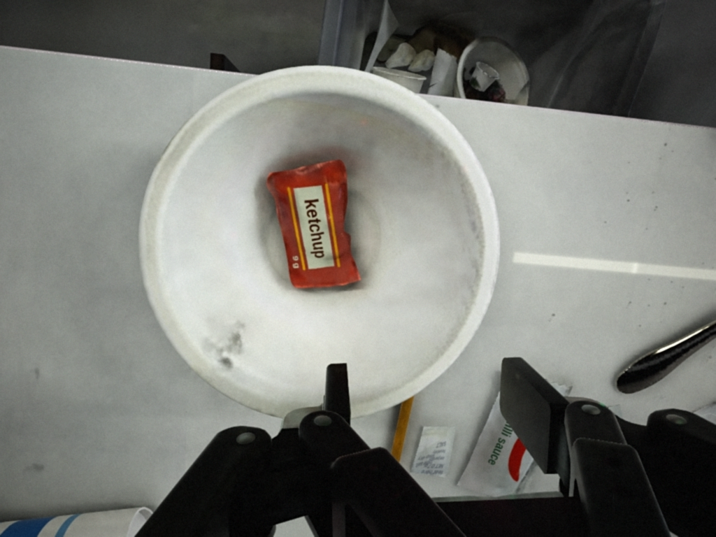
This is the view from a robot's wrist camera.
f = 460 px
Input: Between the black utensil at (689,345) and the thin brown stick at (404,422), what's the distance?
Options: 14.4 in | 7.1 in
Output: 7.1 in
Input: Depth check: is the small red packet at (331,263) in front of the surface at (524,434) from the camera's point of view?
Options: Yes | No
Output: No
Input: How far is the surface at (356,417) away from the small red packet at (331,263)?
Options: 3.2 in | 1.6 in | 6.3 in
Output: 3.2 in
Input: Which is farther away in this picture, the surface at (329,54) or the black utensil at (689,345)?
Options: the black utensil at (689,345) | the surface at (329,54)
Output: the surface at (329,54)
Input: Check which of the surface at (431,209) and the surface at (112,519) is farther from the camera.
Options: the surface at (112,519) | the surface at (431,209)
Output: the surface at (112,519)
Input: What's the spatial distance between the surface at (524,434) and the surface at (431,209)?
Options: 8.7 in | 32.4 in | 4.5 in | 16.8 in
Output: 4.5 in
Input: Guess how far the surface at (289,35) is from the lens.
Options: 70.0 in | 23.4 in | 40.5 in
Output: 40.5 in
